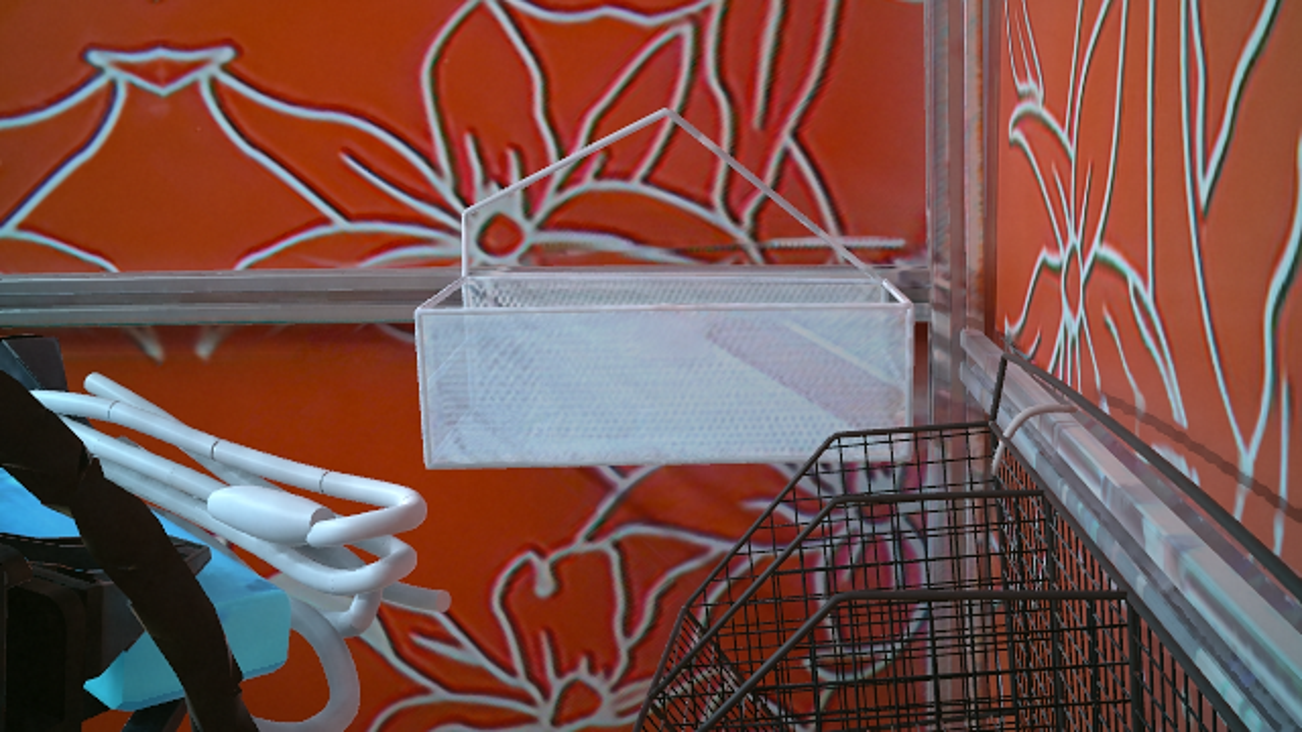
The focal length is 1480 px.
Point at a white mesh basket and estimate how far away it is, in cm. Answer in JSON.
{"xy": [721, 354], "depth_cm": 73.8}
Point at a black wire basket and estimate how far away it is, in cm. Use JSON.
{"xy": [1056, 606], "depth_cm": 49.6}
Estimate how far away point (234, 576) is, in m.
0.38
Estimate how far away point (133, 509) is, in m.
0.20
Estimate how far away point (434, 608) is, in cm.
41.6
